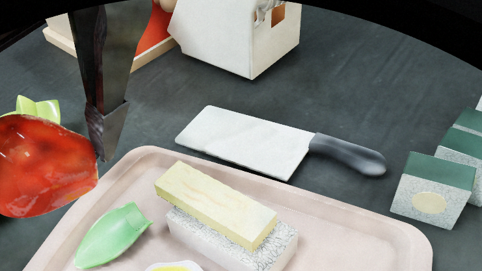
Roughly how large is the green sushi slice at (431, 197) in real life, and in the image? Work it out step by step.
Actual span: about 4.1 cm
Edges: (424, 222), (443, 159)
Apparent span = sqrt((443 - 424)^2 + (222 - 159)^2) = 66 px
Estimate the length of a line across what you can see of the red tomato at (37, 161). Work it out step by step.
Actual span: about 4.5 cm
Edges: (25, 114), (51, 211)
Apparent span = sqrt((51 - 25)^2 + (211 - 114)^2) = 100 px
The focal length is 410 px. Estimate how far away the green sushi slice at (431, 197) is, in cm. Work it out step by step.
Depth = focal length * actual span / apparent span = 410 * 4.1 / 66 = 25.5 cm
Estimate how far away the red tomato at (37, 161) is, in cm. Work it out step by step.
Depth = focal length * actual span / apparent span = 410 * 4.5 / 100 = 18.4 cm
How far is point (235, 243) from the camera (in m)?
0.238
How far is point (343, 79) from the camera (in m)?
0.365
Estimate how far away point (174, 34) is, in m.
0.408
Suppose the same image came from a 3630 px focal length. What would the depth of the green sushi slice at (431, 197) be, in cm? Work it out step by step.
Depth = focal length * actual span / apparent span = 3630 * 4.1 / 66 = 225.5 cm
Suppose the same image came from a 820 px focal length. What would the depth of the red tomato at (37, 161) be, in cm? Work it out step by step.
Depth = focal length * actual span / apparent span = 820 * 4.5 / 100 = 36.9 cm
